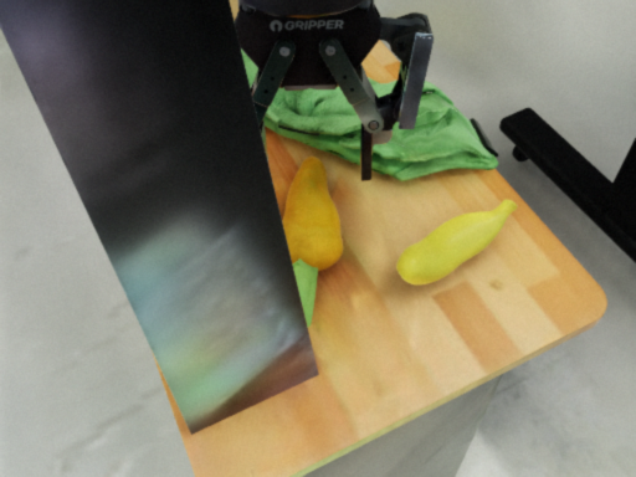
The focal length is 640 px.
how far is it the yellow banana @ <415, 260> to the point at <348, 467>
distance from the yellow banana @ <415, 260> to the point at <348, 467> is roughly 11.2 inches
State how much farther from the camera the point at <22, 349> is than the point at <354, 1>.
Along the optical axis, the point at <22, 349> is offset behind the point at <354, 1> by 29.0 inches.
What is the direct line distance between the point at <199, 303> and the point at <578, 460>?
As the crow flies, the point at <199, 303> to the point at <578, 460> is 32.4 inches.
